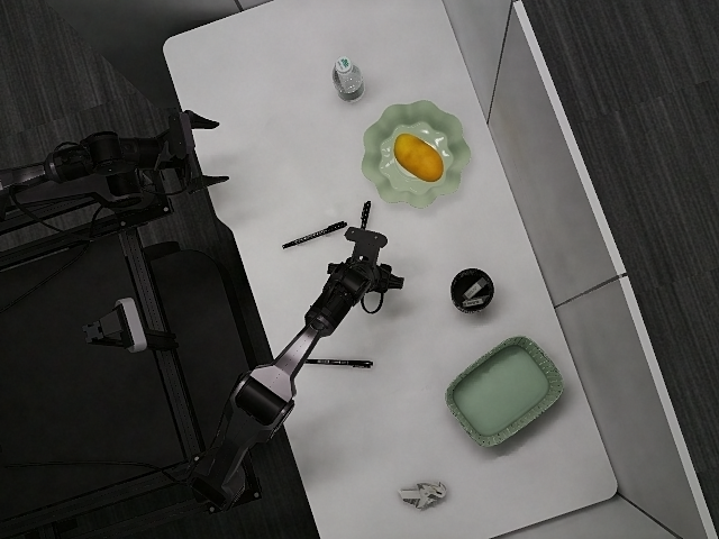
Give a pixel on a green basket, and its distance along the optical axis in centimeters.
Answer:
[510,383], 203.1 centimeters

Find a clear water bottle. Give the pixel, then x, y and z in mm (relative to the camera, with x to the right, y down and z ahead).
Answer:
(351, 92), at (-17, -355, 2040)

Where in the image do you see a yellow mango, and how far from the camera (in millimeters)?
(417, 158), 2041 millimeters

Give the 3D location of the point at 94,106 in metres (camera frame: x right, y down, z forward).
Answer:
(-0.767, -0.474, 2.944)

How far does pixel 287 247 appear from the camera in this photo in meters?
2.092

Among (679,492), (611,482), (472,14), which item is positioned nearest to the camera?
(679,492)

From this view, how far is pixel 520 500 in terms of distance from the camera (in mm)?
2009

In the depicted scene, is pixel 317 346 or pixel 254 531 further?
pixel 254 531

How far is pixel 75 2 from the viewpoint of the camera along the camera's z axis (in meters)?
2.101

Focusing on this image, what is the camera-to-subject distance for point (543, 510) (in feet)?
6.574

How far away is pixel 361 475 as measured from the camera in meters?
2.038

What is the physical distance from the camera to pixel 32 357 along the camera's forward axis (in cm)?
212.4

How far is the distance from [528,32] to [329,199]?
78.9 centimetres

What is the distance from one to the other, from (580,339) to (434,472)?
0.411 metres

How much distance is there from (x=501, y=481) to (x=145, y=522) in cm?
72.1

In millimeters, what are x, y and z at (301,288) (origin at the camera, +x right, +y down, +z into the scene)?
(-119, 38, 2088)

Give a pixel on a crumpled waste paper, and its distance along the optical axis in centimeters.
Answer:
(426,493), 200.2 centimeters

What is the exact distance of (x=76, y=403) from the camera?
6.910 ft

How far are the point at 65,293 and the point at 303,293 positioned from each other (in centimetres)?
50.5

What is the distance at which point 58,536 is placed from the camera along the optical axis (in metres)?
2.108

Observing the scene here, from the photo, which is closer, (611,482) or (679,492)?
(679,492)
